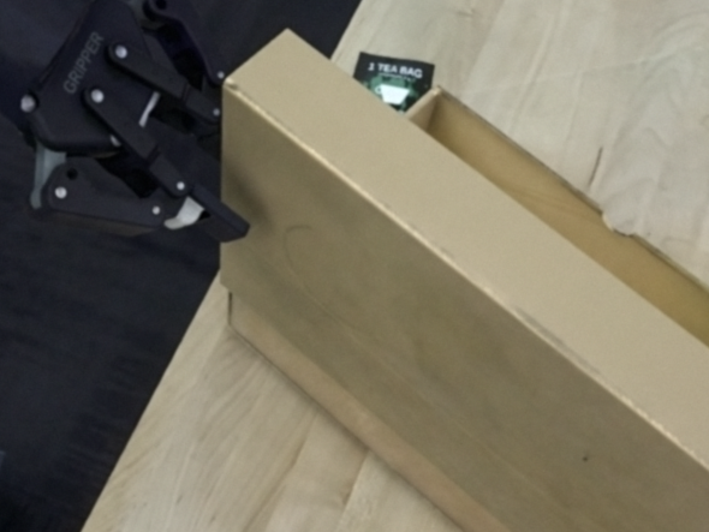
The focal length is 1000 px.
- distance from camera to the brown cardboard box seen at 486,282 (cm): 42
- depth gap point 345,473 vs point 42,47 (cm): 26
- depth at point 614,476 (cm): 45
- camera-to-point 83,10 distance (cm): 42
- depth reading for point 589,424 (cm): 44
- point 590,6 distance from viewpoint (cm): 89
